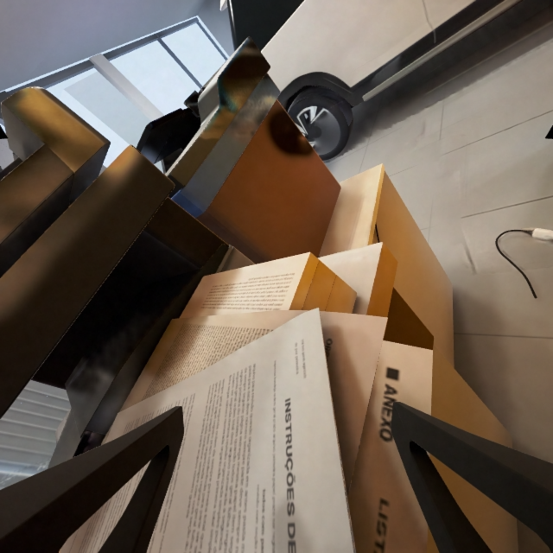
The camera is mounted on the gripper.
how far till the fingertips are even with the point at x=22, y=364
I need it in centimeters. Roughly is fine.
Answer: Estimated 12cm.
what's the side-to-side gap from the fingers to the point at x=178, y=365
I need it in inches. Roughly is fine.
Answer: 4in left, roughly.
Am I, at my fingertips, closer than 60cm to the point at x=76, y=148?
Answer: yes
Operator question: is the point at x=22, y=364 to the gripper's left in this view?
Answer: yes
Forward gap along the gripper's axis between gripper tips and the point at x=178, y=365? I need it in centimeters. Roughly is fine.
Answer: 16cm more.
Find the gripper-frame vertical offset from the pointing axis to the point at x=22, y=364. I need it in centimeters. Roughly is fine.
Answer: Move 4cm down.
